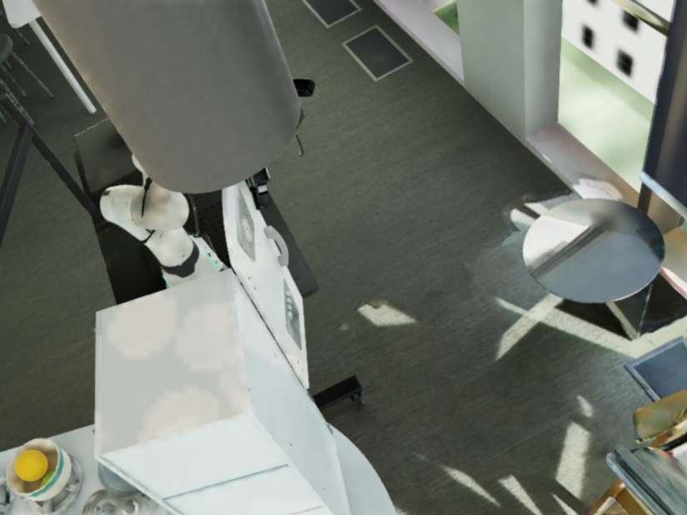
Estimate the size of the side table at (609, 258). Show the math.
Real span ≈ 44.2 cm
Edge pixels: (536, 220), (651, 280)
Span in pixels = sqrt((651 - 536)^2 + (280 - 220)^2) = 130 px
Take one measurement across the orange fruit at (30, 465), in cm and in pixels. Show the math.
Real span ≈ 6.5 cm
Edge pixels: (15, 465), (47, 465)
Span in pixels = 47 - 15 = 32 px
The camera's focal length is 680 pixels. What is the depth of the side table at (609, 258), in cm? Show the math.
Distance = focal length * real span / span in pixels = 680 * 44.2 / 130 = 231.2 cm
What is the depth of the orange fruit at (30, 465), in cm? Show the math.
Distance = focal length * real span / span in pixels = 680 * 6.5 / 32 = 138.1 cm
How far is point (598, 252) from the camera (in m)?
2.316
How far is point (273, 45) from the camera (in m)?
0.469
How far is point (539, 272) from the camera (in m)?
2.342
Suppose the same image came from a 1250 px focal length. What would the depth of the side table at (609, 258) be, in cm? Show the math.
Distance = focal length * real span / span in pixels = 1250 * 44.2 / 130 = 425.0 cm
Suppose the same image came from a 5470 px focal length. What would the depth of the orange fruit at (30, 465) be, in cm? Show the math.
Distance = focal length * real span / span in pixels = 5470 * 6.5 / 32 = 1111.1 cm
